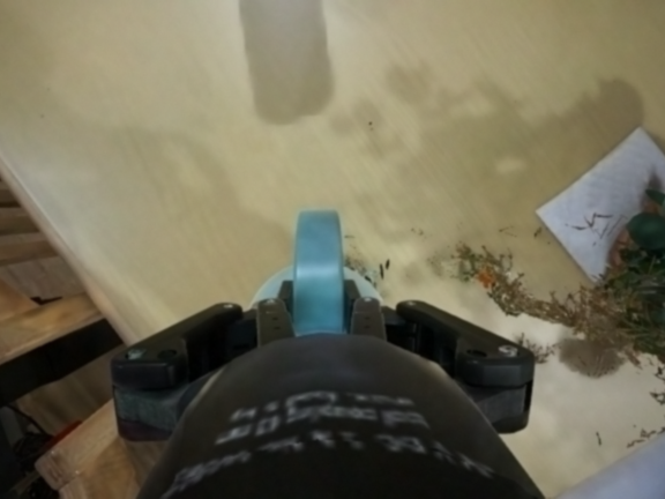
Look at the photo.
How far away is the green foliage @ x=647, y=223 from the hand's fingertips?

Approx. 210 mm

